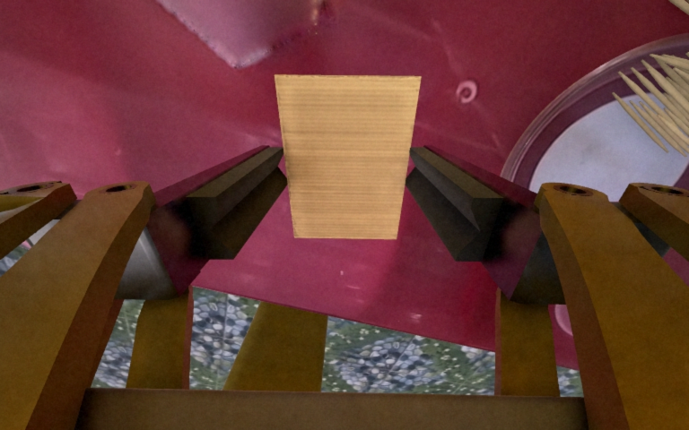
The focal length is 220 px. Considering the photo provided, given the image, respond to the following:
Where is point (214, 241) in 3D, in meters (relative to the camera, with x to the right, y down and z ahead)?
(-0.037, 0.007, 0.063)

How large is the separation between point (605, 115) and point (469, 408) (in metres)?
0.196

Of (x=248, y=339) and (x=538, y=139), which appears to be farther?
(x=248, y=339)

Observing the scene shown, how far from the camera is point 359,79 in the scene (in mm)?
101

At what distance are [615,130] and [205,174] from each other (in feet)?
0.720

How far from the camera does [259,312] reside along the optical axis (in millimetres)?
458

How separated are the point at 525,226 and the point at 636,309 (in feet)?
0.109

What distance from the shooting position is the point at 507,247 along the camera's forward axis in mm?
54

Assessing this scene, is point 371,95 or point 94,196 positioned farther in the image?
point 371,95

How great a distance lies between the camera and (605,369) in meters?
0.016

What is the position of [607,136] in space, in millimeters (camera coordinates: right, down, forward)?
(160, -48, 136)

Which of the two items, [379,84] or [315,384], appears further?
[315,384]

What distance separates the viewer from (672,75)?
11.9cm

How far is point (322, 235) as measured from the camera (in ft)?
0.456

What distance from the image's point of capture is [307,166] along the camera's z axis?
0.119 m

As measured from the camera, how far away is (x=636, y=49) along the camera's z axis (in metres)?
0.111

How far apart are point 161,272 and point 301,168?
0.081m
